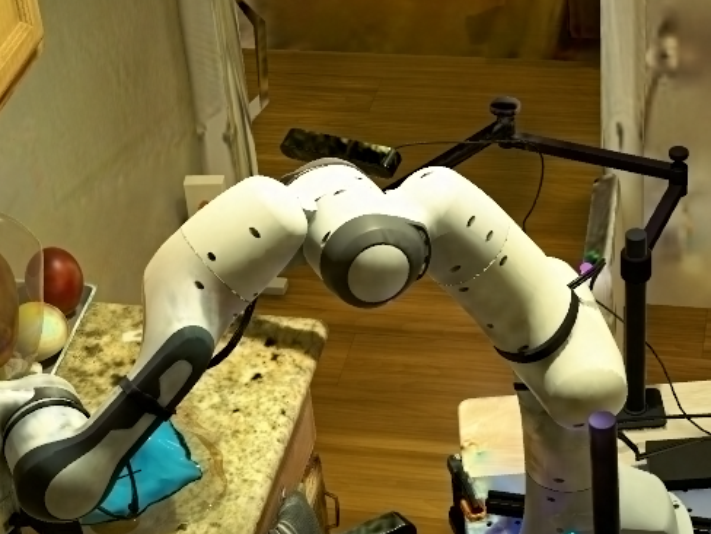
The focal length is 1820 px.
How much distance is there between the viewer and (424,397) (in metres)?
3.99

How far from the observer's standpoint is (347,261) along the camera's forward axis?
1.89m

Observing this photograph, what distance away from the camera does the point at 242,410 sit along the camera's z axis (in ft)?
8.49

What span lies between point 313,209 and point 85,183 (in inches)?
65.06

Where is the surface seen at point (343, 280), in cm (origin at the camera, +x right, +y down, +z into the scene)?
(-1.3, 1.4, 189.6)

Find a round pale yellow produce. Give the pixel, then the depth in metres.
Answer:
(51, 326), 2.659 metres

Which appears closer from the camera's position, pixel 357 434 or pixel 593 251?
pixel 593 251

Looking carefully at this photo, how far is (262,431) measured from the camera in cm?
254.9

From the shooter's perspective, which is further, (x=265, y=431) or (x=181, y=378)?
(x=265, y=431)

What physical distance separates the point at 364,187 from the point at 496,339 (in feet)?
0.82

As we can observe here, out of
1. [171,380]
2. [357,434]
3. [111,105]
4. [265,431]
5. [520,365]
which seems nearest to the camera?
[171,380]

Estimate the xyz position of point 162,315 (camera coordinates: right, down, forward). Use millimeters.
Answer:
(-200, 51, 1897)

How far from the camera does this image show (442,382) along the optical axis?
402.1 centimetres

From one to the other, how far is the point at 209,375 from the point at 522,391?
24.10 inches

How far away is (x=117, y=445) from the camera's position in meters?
1.89

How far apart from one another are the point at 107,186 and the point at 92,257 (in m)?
0.15

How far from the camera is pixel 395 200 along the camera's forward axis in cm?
197.5

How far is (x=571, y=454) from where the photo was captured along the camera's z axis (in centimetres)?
218.7
